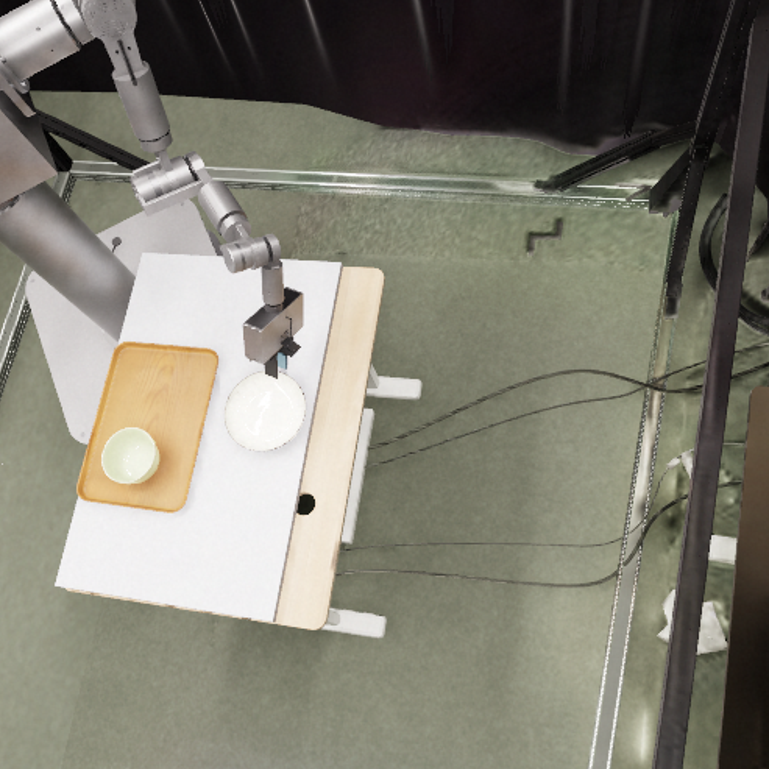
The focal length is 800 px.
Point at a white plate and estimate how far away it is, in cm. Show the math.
Pixel: (273, 415)
Edges: (224, 411), (305, 411)
Size in pixels = 305 − 224 = 81 px
Actual size ≈ 17.7 cm
Distance from the camera = focal length × actual size / size in pixels = 800 × 17.7 / 81 = 174.8 cm
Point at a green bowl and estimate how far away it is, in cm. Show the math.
Pixel: (139, 456)
Edges: (130, 427), (130, 483)
Size in pixels = 483 − 427 = 56 px
Actual size ≈ 12.0 cm
Distance from the camera = focal length × actual size / size in pixels = 800 × 12.0 / 56 = 171.4 cm
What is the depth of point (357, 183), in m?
2.57
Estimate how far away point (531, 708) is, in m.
2.07
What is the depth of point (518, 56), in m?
2.24
